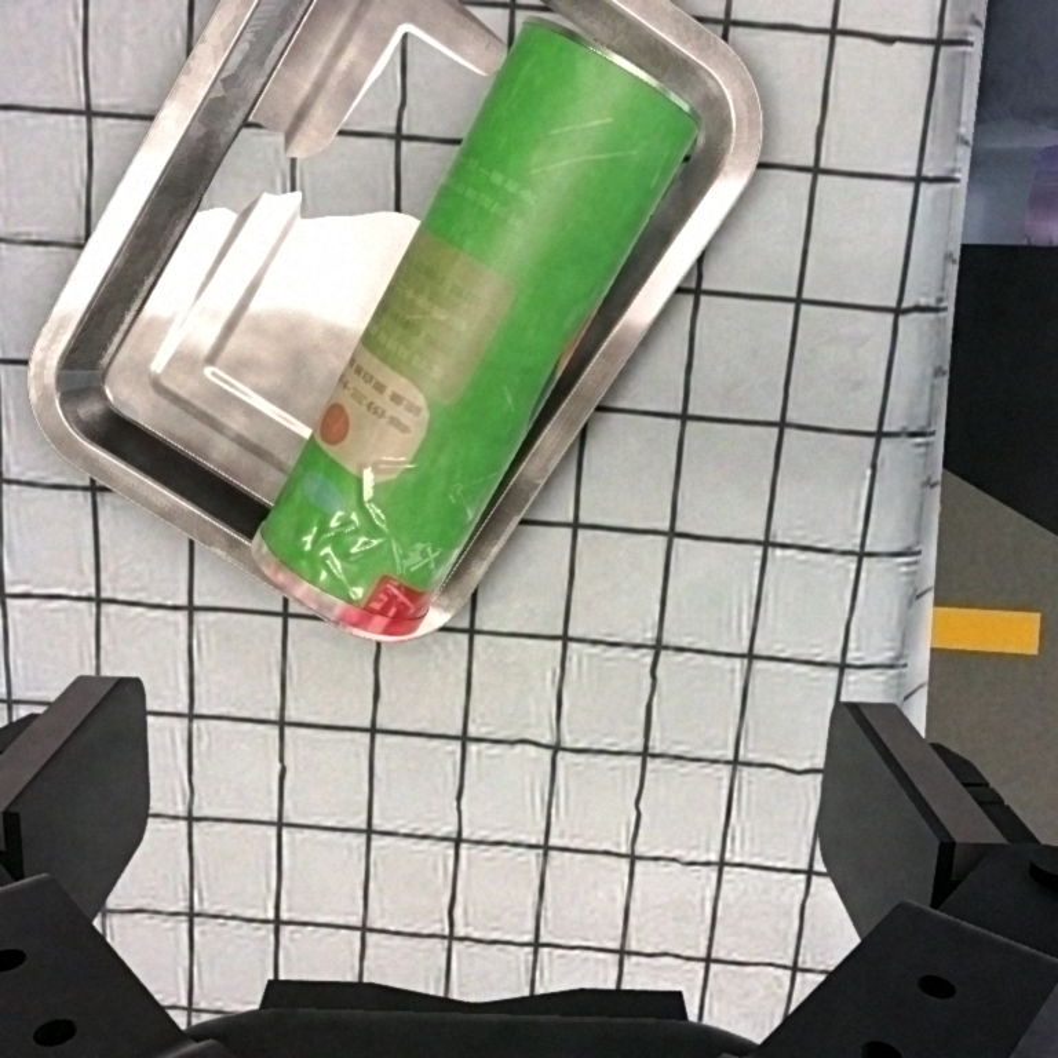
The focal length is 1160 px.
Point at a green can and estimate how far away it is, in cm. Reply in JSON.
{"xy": [525, 154], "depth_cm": 35.8}
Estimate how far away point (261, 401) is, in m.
0.444
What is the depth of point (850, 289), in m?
0.428
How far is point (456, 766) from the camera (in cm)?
48.1
